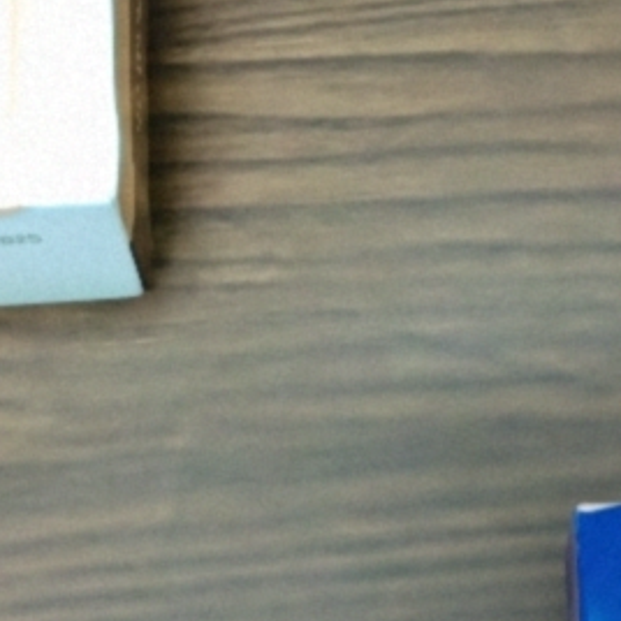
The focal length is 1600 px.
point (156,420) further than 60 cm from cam nope
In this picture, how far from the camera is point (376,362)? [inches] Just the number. 9.9
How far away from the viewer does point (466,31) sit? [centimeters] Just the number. 27.4
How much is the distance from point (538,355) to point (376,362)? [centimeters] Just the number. 2.5
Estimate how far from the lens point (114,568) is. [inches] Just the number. 9.5
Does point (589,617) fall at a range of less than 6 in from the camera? nope
